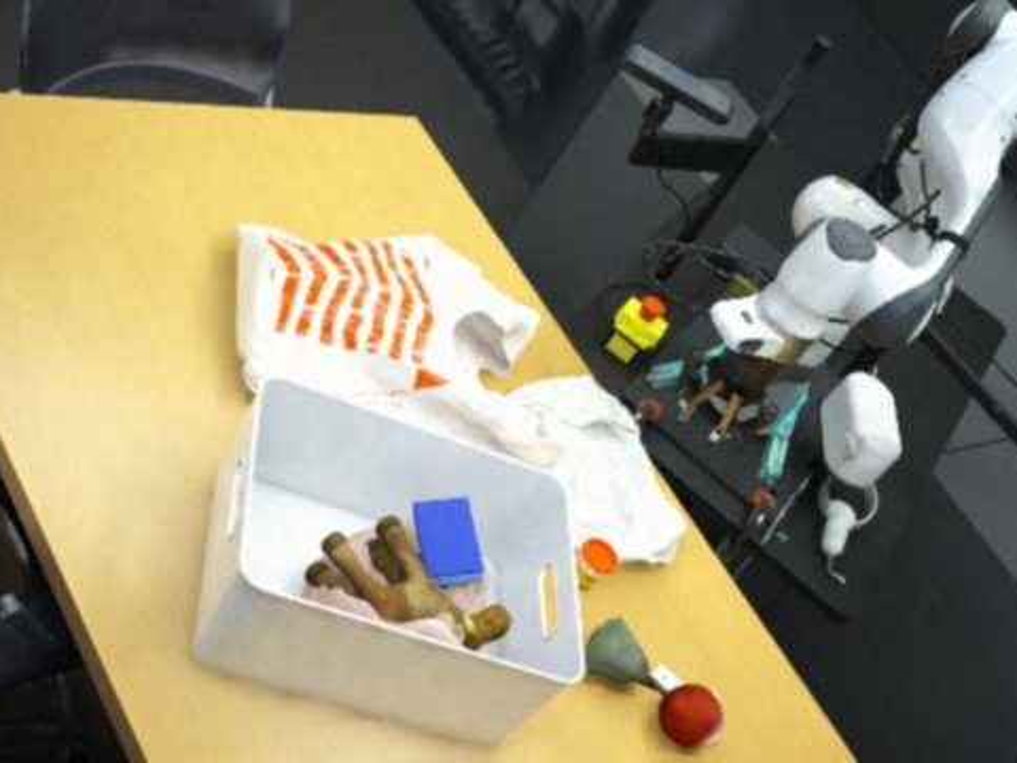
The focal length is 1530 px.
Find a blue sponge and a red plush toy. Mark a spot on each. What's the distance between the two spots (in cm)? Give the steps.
Blue sponge: at (458, 562), depth ≈ 165.7 cm
Red plush toy: at (681, 702), depth ≈ 177.7 cm
Gap in the image plane ≈ 30.9 cm
Depth gap = 177.7 - 165.7 = 12.0 cm
Straight-line distance = √(gap in the image plane² + depth gap²) = √(30.9² + 12.0²) = 33.1 cm
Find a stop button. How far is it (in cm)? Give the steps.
Pixel: (638, 333)
Edge pixels: (614, 356), (658, 301)
Size in the image = √((658 - 614)² + (356 - 301)²) = 70 px
Actual size ≈ 10.9 cm
Distance from the camera = focal length · actual size / size in the image = 1530 · 10.9 / 70 = 238.2 cm
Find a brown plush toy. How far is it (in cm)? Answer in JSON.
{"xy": [429, 600], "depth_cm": 161.5}
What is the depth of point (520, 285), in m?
2.31
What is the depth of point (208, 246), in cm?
199.4
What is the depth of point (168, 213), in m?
2.00
